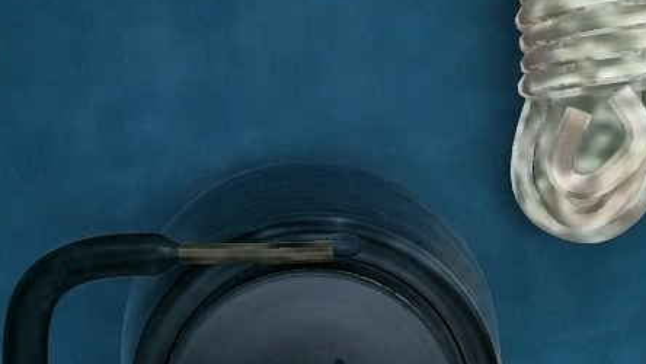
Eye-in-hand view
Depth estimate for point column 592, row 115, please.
18.6 cm

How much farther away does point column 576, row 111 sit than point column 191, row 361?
2.5 cm

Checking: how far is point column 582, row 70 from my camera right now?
17.9 cm

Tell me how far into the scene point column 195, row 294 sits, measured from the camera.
16.0 cm

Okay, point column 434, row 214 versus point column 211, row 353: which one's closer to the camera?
point column 211, row 353

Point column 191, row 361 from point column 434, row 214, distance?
7.1 cm

